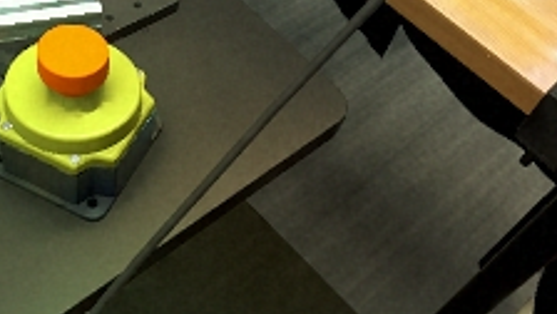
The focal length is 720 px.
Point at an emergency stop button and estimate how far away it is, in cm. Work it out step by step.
Position in the image: (98, 100)
Opposite edges: (27, 191), (116, 49)
Span in the image = √((116 − 27)² + (191 − 49)²) = 168 px
True span ≈ 10.1 cm
Depth = focal length × true span / span in the image = 720 × 10.1 / 168 = 43.3 cm
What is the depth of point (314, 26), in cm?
180.1
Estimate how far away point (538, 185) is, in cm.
162.2
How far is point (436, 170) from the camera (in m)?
1.597
